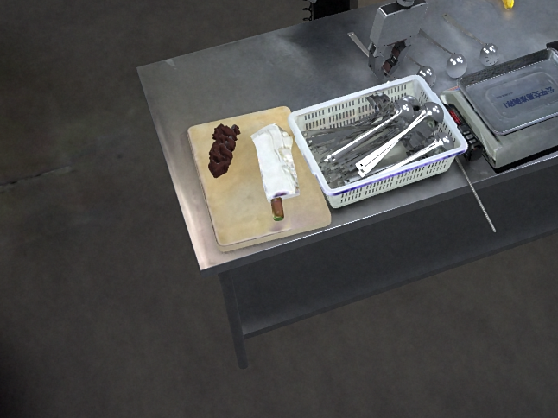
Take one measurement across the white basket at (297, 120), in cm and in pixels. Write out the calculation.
Actual size ~ 43.4 cm
Opposite edges: (306, 162), (449, 114)
Apparent size = sqrt((449 - 306)**2 + (162 - 114)**2) = 151 px
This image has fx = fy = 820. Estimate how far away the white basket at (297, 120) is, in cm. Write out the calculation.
Depth = focal length * actual size / apparent size = 820 * 43.4 / 151 = 235.7 cm
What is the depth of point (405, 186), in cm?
231.3
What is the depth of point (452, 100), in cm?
242.7
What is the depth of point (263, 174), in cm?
227.9
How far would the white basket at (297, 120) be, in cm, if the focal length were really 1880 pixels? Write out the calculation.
Depth = focal length * actual size / apparent size = 1880 * 43.4 / 151 = 540.3 cm
